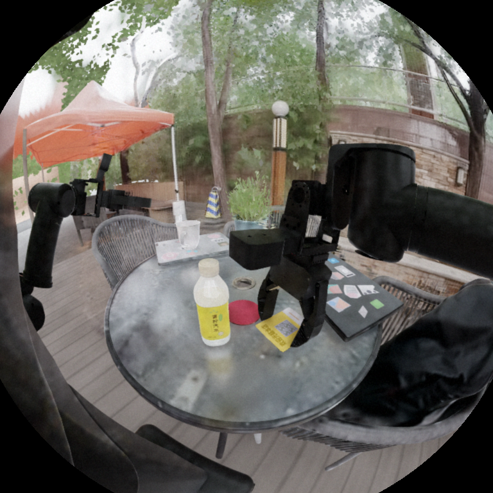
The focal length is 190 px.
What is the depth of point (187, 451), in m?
0.370
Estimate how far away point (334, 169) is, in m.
0.194
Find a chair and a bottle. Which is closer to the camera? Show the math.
Chair: at (108, 275), depth ≈ 60.9 cm
Bottle: at (212, 303), depth ≈ 28.1 cm
Comparison: 28.1 < 60.9
Closer to the camera: bottle
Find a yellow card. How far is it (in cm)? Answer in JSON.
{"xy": [280, 333], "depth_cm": 31.4}
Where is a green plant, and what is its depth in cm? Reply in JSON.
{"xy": [239, 197], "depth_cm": 74.0}
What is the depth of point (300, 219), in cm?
21.7
